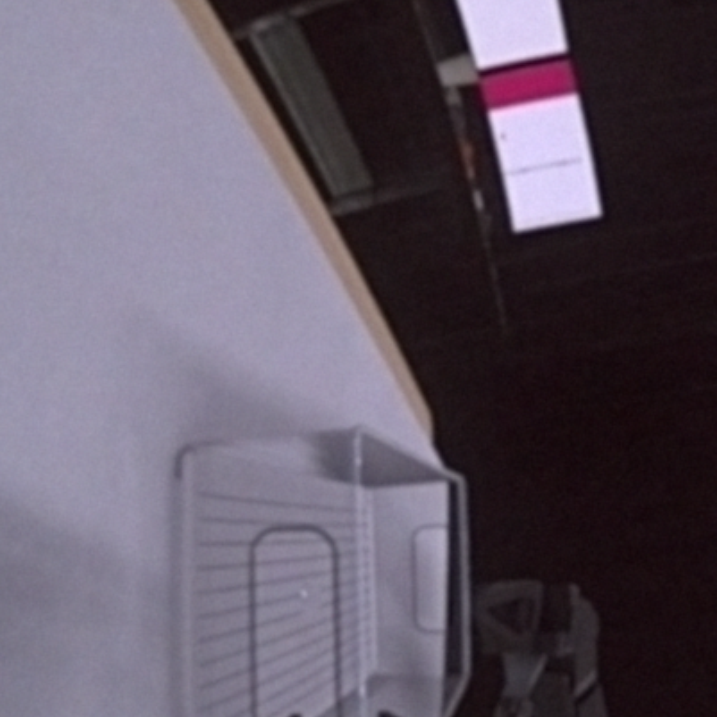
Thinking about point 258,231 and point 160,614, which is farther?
point 258,231

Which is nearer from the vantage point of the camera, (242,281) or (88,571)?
(88,571)

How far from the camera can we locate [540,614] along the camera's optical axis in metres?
0.465

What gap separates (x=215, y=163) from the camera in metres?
0.275

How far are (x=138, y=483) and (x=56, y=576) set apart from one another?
0.051 metres

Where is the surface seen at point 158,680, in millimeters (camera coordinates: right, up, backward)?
(-72, -122, -172)

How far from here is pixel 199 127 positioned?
0.262 m

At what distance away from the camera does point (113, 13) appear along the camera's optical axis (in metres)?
0.197

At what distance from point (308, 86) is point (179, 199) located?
1591mm

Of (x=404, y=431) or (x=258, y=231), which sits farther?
(x=404, y=431)

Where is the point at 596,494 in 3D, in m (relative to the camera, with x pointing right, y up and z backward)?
(0.817, -0.459, -1.724)

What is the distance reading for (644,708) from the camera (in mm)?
1347

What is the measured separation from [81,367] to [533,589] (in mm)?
436

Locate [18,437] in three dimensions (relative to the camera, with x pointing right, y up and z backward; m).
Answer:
(-0.098, -0.024, -0.137)

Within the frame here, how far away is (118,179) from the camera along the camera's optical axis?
196mm

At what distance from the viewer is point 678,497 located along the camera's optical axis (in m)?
1.608

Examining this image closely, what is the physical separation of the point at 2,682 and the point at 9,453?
0.067 meters

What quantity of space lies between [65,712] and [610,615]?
173.9 centimetres

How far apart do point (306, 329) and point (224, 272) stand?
103mm

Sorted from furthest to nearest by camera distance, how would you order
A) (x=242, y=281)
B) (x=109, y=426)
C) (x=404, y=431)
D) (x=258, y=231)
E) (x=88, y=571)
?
(x=404, y=431)
(x=258, y=231)
(x=242, y=281)
(x=109, y=426)
(x=88, y=571)

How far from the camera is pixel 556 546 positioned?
1.655 m

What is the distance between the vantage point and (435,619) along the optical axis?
24.89 inches

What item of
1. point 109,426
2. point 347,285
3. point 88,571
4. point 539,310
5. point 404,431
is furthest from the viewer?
point 539,310
